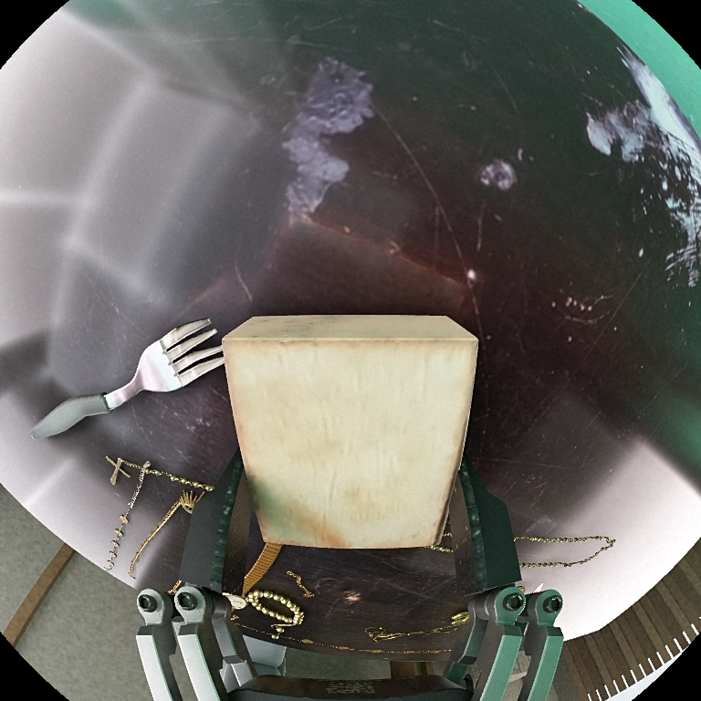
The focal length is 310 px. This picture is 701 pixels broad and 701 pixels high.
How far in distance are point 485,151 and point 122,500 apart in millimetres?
274

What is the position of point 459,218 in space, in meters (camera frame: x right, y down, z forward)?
(0.040, -0.049, 0.103)

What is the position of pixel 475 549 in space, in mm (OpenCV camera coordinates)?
(35, 56, 70)

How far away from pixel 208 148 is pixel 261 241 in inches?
1.80

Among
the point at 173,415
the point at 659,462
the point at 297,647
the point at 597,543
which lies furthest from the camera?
the point at 297,647

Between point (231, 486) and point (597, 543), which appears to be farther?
point (597, 543)

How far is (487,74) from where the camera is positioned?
82mm

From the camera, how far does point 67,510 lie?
16.2 cm

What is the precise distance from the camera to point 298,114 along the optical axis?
9.0 centimetres

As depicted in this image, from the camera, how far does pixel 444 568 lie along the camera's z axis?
0.17 m

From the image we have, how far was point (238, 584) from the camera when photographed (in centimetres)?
7.3

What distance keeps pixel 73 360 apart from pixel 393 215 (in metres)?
0.17

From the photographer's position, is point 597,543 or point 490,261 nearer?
point 490,261

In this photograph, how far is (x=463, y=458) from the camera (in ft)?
0.31

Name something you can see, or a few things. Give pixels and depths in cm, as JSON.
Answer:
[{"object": "gold eye pendant necklace", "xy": [176, 505], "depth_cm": 14.5}, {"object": "gold rosary necklace", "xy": [549, 538], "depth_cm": 16.0}, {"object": "grey handled fork", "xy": [161, 371], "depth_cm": 11.7}, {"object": "gold bead bracelet", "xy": [267, 594], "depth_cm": 16.8}, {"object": "cream box sleeve", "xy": [340, 477], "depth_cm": 9.2}]

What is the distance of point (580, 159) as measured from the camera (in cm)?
9.1

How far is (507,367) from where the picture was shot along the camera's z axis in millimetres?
121

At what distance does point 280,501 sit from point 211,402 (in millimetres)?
55
